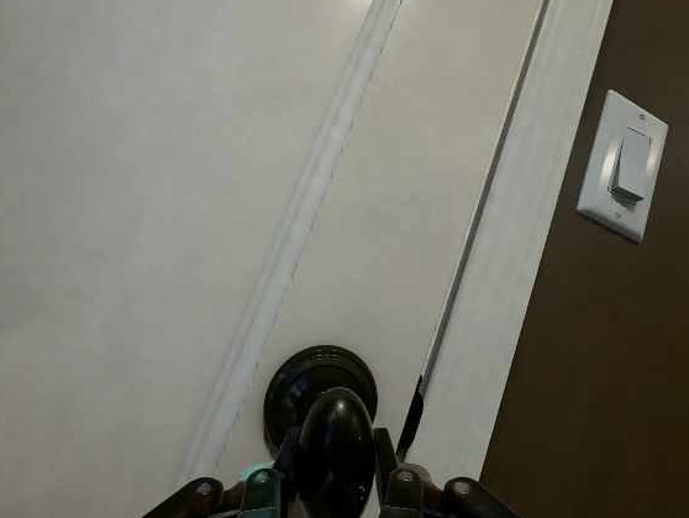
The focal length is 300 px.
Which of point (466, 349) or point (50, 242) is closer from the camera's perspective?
point (50, 242)

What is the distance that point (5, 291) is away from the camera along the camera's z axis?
16.8 cm

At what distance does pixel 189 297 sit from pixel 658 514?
1.372 feet

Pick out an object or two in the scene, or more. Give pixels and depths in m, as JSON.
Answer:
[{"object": "light switch", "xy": [630, 171], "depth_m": 0.248}]

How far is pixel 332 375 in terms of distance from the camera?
17.9 cm

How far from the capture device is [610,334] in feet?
0.828

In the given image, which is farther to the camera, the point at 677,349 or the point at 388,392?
the point at 677,349

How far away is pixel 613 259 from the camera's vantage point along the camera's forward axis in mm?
254

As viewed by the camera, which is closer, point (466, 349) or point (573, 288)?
point (466, 349)

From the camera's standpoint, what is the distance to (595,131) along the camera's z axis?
252 mm

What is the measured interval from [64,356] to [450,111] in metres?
0.283

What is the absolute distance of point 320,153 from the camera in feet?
0.649

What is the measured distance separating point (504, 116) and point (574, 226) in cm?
11.0

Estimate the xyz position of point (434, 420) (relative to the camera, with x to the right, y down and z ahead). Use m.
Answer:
(0.062, 0.110, 0.209)

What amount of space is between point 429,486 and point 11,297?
0.747ft

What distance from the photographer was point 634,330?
0.258m

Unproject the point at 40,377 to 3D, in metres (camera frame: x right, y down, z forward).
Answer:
(-0.165, 0.064, 0.171)

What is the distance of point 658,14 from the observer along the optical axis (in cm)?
27.1
